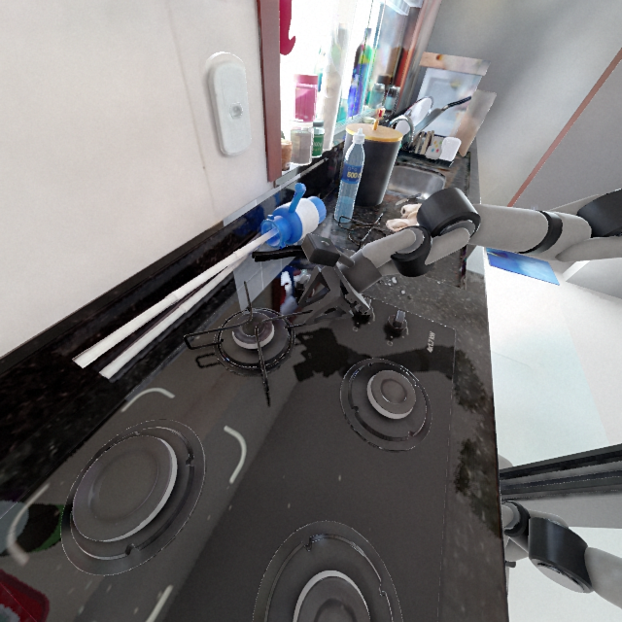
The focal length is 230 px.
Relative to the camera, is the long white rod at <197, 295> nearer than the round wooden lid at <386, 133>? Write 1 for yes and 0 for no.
1
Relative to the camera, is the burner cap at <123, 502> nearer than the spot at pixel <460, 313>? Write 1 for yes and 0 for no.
1
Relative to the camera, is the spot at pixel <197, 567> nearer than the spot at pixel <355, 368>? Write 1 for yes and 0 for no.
1
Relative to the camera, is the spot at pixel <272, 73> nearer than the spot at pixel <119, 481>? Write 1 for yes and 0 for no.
0
